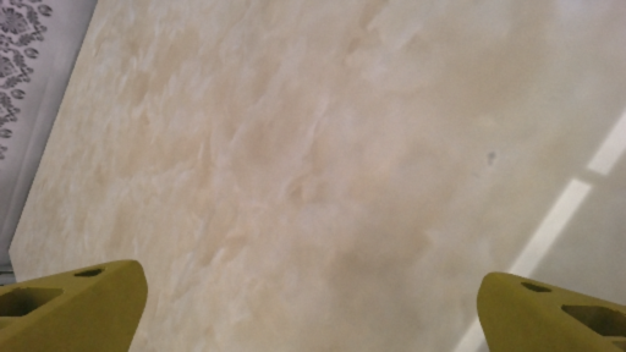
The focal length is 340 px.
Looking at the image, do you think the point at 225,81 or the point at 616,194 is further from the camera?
the point at 225,81

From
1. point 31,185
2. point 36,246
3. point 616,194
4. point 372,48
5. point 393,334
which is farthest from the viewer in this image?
point 31,185

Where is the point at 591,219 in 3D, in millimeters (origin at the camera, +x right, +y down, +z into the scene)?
(106, 16, 129)

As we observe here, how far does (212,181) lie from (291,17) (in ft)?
0.44

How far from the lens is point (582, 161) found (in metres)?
0.13

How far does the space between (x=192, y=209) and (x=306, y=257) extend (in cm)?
11.8

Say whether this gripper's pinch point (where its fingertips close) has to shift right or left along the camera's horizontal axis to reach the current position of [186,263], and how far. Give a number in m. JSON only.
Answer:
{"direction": "left", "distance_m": 0.099}

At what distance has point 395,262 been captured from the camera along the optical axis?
0.559ft

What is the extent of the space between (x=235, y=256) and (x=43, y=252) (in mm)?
365

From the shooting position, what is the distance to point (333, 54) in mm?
211

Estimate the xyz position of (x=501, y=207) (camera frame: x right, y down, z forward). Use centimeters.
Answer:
(8.2, 1.3, 14.7)

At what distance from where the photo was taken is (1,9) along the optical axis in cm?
41.6

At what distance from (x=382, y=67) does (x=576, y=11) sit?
86mm

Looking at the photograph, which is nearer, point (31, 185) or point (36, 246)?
point (36, 246)

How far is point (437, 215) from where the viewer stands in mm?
162

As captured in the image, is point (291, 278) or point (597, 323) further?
point (291, 278)

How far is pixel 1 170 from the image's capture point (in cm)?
49.3

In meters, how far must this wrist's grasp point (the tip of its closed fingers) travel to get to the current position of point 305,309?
0.11

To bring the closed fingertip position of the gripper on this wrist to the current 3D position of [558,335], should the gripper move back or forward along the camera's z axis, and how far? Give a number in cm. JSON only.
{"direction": "back", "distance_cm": 2.7}

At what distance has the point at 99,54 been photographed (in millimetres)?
425

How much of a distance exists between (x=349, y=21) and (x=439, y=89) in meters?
0.08

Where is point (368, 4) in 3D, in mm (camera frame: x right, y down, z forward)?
(33, -102, 201)

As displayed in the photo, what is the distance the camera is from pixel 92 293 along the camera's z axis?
0.07m

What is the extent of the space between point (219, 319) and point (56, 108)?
1.497 ft

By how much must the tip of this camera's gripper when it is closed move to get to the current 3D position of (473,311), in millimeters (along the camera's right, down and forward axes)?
(70, 26, 55)

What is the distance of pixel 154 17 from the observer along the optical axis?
1.162 ft

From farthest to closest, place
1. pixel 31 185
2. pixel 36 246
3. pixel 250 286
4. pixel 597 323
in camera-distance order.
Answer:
pixel 31 185 → pixel 36 246 → pixel 250 286 → pixel 597 323
